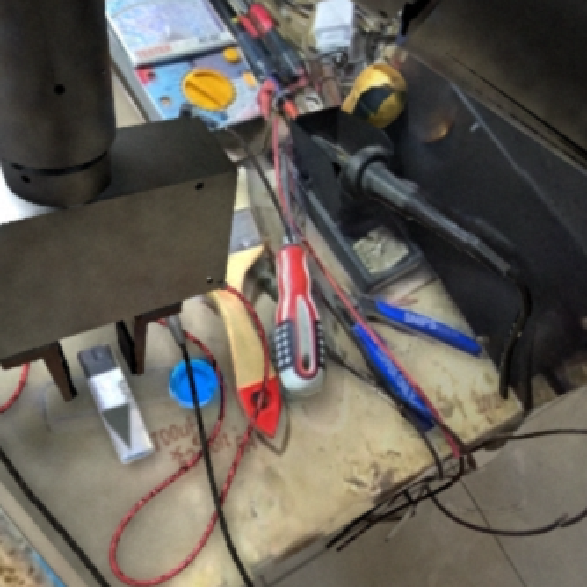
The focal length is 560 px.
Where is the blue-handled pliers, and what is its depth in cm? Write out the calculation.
Position in the image: (419, 324)
Endpoints: (350, 303), (484, 350)
Size in the image = √((484 − 350)² + (350 − 303)²) = 142 px
Actual size ≈ 11.4 cm
Depth = focal length × actual size / size in the image = 560 × 11.4 / 142 = 45.0 cm
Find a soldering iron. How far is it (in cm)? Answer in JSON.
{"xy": [362, 183], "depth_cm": 42.1}
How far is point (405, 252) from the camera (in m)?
0.46
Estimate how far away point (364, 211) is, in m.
0.48
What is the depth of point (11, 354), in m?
0.27
